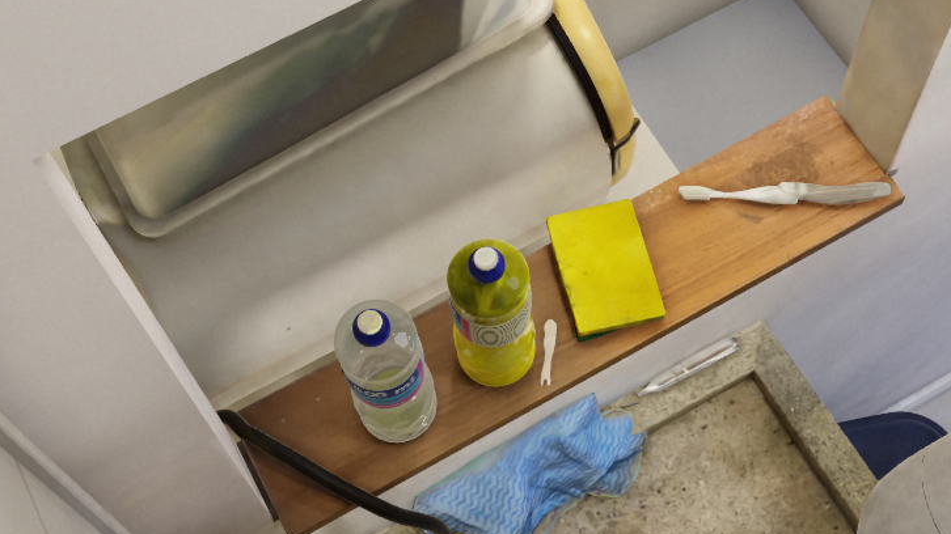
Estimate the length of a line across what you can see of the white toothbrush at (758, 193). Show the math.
Physical size ~ 18.0 cm
Edges: (678, 193), (890, 193)
Size in pixels = 890 - 678 = 212 px
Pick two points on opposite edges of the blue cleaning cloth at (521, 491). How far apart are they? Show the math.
Physical size ~ 19.8 cm
Edges: (453, 531), (631, 428)
Size in pixels = sqrt((631 - 453)**2 + (531 - 428)**2) = 206 px
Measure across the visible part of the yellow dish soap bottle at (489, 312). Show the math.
Physical size ~ 5.8 cm
Edges: (453, 317), (530, 308)
Size in pixels = sqrt((530 - 453)**2 + (317 - 308)**2) = 78 px
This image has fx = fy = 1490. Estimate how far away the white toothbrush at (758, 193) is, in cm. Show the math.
Depth = focal length * physical size / size in pixels = 1490 * 18.0 / 212 = 126.5 cm
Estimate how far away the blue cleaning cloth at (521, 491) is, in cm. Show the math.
Depth = focal length * physical size / size in pixels = 1490 * 19.8 / 206 = 143.2 cm
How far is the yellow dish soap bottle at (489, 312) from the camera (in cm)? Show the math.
Depth = focal length * physical size / size in pixels = 1490 * 5.8 / 78 = 110.8 cm
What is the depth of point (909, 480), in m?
0.899
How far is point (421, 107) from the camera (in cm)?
123.9
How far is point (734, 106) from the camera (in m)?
2.579
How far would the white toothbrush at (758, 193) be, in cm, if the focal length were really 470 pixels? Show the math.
Depth = focal length * physical size / size in pixels = 470 * 18.0 / 212 = 39.9 cm
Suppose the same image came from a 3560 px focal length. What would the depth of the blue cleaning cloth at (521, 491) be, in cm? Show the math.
Depth = focal length * physical size / size in pixels = 3560 * 19.8 / 206 = 342.2 cm
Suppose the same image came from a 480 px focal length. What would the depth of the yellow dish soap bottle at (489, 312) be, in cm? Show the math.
Depth = focal length * physical size / size in pixels = 480 * 5.8 / 78 = 35.7 cm
